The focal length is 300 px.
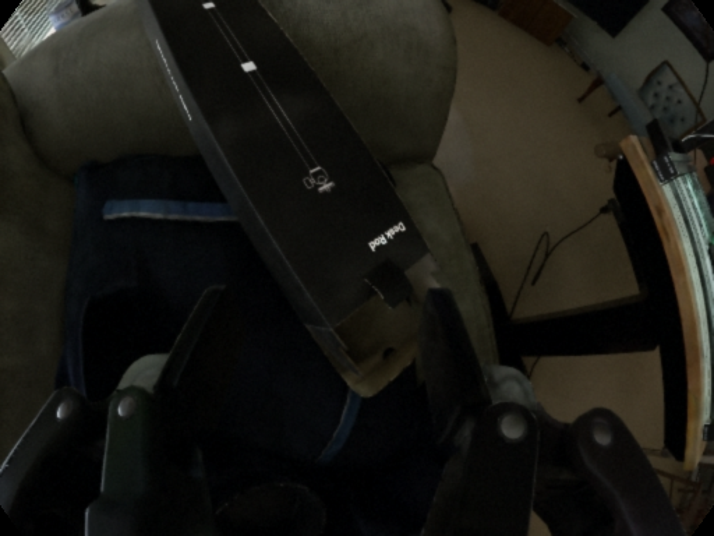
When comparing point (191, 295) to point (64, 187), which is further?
point (64, 187)

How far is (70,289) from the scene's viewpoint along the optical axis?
0.18 metres

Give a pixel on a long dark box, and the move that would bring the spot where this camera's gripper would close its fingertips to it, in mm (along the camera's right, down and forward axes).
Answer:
(367, 258), offset (15, -16, 84)

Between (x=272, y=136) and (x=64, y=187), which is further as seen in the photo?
(x=64, y=187)

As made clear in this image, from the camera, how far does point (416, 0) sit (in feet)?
0.92

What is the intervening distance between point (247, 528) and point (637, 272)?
1.82 metres

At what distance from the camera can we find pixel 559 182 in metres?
1.18

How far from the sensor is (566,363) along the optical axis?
947 mm

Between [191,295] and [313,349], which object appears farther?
[313,349]

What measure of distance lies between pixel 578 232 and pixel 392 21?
1321mm

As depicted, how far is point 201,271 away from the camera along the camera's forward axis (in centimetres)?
19.6

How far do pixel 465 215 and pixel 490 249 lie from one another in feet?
0.50

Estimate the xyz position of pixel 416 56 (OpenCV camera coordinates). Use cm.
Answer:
(7.8, -27.7, 31.3)

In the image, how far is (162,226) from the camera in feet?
0.64

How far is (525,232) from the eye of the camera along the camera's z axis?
3.444ft

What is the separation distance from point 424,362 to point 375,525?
8.40 inches

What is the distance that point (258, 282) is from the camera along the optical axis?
0.20m

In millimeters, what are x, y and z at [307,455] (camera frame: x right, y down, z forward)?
(-42, 160, 215)
